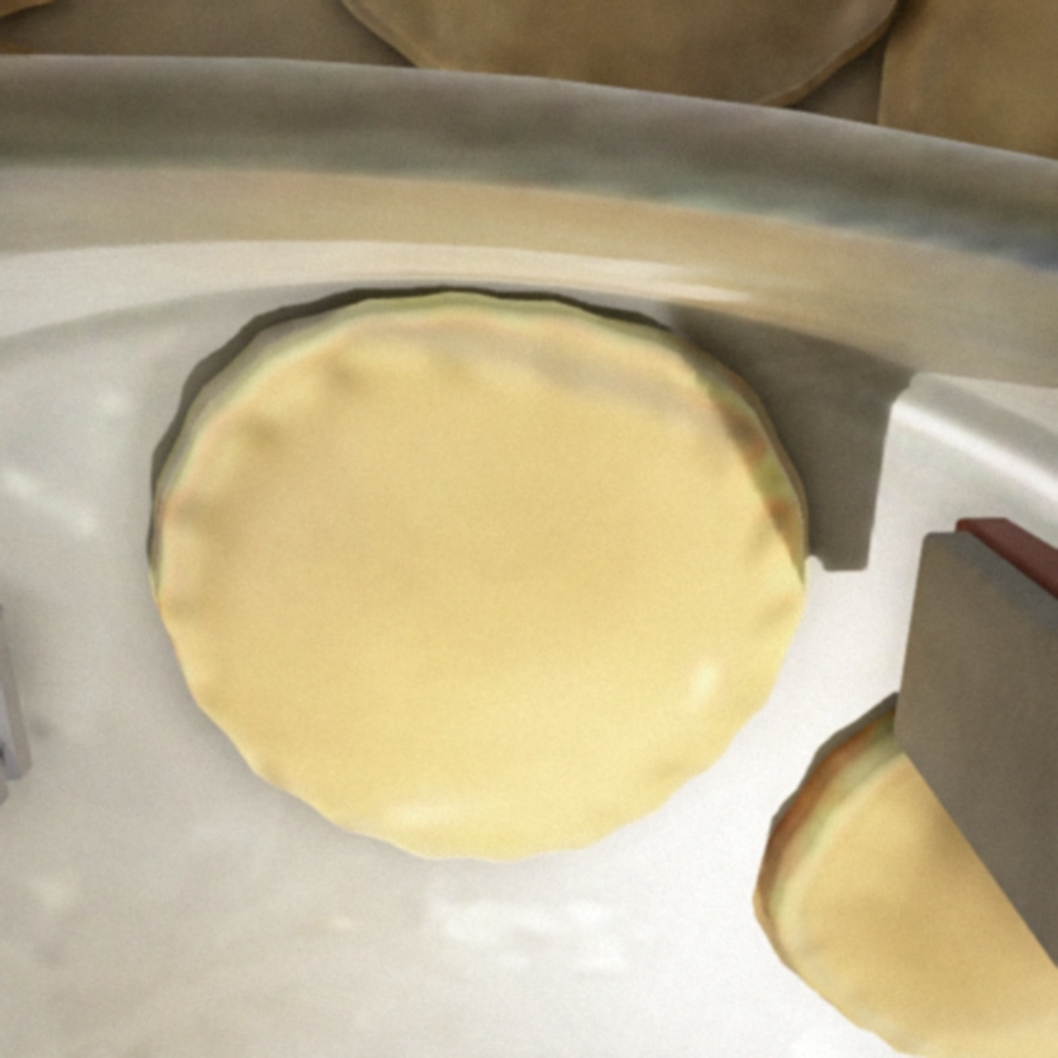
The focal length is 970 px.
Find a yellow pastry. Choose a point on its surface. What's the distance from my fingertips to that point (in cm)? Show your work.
Where the fingertips would meet: pixel (466, 641), depth ≈ 7.5 cm
Yellow pastry: pixel (579, 531), depth ≈ 7.6 cm
Ahead = object depth - fingertip depth = 7.6 - 7.5 = 0.1 cm
Right of the fingertips ≈ 0.9 cm
Down from the fingertips ≈ -0.9 cm
Total distance = sqrt(ahead^2 + right^2 + down^2) = sqrt(0.1^2 + 0.9^2 + (-0.9)^2) = 1.3 cm
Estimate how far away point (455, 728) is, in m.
0.081
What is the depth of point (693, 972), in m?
0.104
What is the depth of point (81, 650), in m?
0.087
